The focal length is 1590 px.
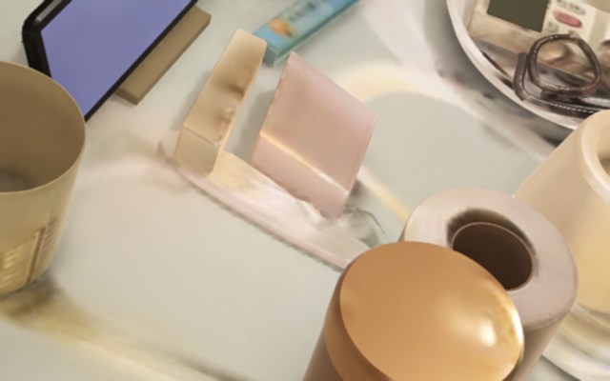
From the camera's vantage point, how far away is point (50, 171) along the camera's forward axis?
0.822 meters

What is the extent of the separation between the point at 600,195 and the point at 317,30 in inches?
9.33

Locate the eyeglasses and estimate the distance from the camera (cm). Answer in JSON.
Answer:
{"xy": [546, 97], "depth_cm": 95.7}

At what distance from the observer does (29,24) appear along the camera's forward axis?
0.806m

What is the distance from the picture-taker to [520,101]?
970 mm

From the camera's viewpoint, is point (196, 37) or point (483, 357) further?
point (196, 37)

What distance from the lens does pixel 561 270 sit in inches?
29.54

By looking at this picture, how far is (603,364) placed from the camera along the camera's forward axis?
0.852 m

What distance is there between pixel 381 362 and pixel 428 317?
33mm

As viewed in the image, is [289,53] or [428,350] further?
[289,53]

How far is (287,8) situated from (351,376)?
0.391m

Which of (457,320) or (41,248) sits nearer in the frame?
(457,320)

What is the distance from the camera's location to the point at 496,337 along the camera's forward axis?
0.650 m

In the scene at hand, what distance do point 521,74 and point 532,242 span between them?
0.222m

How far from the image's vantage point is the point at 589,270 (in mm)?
840

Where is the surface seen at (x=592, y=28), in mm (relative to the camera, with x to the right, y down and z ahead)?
(182, -103, 1009)

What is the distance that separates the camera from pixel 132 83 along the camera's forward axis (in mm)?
905

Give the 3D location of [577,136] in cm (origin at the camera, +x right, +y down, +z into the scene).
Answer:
(14.4, -2.9, 84.5)
